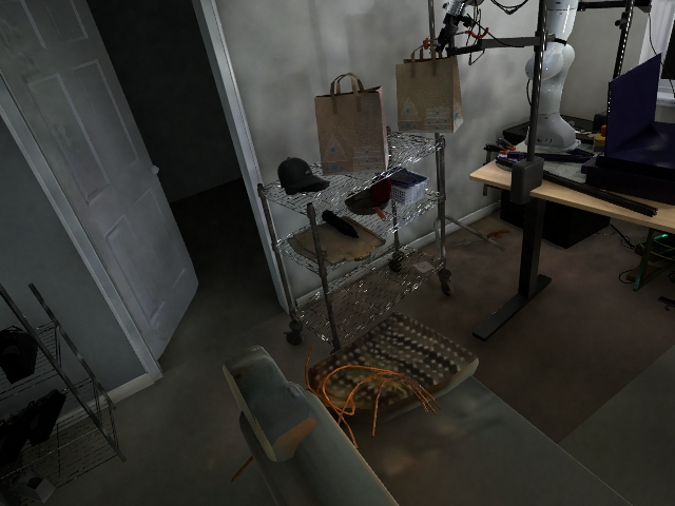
How far back from the lens is the point at 583,427?
A. 3.3 meters
B. 1.9 meters
B.
How far back from the lens is the point at 331,374?
A. 1.5 meters
B. 0.7 meters
C. 0.4 meters
D. 3.1 meters
A.
What is the distance between the camera and the laptop at pixel 624,147?
A. 3.3 meters
B. 1.6 meters
B.
what depth is the brown gift bag at pixel 362,128 at
A. 0.6 meters
B. 2.0 meters
C. 1.1 meters
B.
Please give distance of the black baseball cap at pixel 289,175 from the wire rack at pixel 295,328.
A. 5.3 meters
B. 1.7 meters
C. 3.0 meters
D. 1.0 meters
D.
Say which is nearer to the lens: the black baseball cap at pixel 289,175 or the wire rack at pixel 295,328.
A. the black baseball cap
B. the wire rack
A.
Checking: how far is the point at 627,167 from my camera right now?
A. 0.8 meters
B. 1.5 meters
B.
what depth is the point at 375,198 at
A. 2.4 meters
B. 1.5 meters
A.
